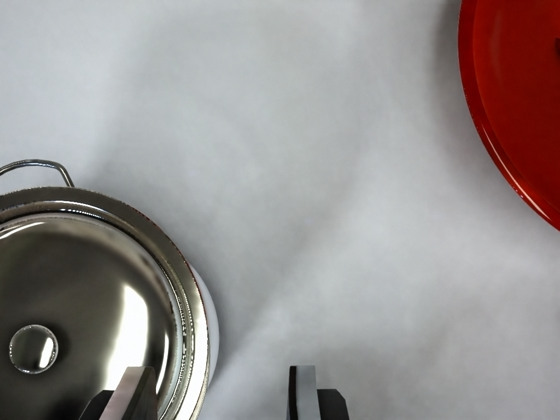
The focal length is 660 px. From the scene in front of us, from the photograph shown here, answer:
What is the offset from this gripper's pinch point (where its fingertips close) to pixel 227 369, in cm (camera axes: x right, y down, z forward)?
(-0.7, 1.9, 10.4)

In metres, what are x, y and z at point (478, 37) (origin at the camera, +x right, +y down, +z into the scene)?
(0.076, -0.066, 0.252)

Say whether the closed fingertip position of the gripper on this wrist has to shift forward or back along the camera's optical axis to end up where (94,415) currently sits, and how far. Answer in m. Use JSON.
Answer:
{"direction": "back", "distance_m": 0.021}

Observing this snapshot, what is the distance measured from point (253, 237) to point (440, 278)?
0.266ft

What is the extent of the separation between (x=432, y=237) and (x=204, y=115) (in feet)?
0.364

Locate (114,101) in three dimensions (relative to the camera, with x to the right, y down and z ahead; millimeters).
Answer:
(-72, -47, 287)

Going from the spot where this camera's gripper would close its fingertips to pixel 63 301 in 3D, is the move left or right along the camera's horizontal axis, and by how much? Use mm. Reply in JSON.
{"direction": "left", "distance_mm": 51}

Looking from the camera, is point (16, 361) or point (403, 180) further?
point (403, 180)

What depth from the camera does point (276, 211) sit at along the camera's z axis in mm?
282

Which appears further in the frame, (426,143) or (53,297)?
(426,143)

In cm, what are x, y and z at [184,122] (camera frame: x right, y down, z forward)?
(-4.1, -3.8, 28.6)

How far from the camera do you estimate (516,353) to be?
0.904 ft

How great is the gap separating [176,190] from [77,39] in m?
0.080

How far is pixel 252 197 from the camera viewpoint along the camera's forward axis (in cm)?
28.2

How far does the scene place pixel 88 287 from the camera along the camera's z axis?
204 mm

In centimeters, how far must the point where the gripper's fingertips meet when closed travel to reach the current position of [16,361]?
6.5

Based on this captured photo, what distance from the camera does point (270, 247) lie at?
0.919 feet

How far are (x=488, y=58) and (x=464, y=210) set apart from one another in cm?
6.4

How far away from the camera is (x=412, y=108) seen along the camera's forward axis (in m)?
0.286

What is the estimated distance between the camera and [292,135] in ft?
0.935

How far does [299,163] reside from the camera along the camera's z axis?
0.284 m

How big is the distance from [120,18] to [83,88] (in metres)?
0.035

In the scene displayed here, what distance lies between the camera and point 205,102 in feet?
0.940

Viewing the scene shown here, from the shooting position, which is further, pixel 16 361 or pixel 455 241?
pixel 455 241

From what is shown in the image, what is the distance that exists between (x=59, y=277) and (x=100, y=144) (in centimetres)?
9.5
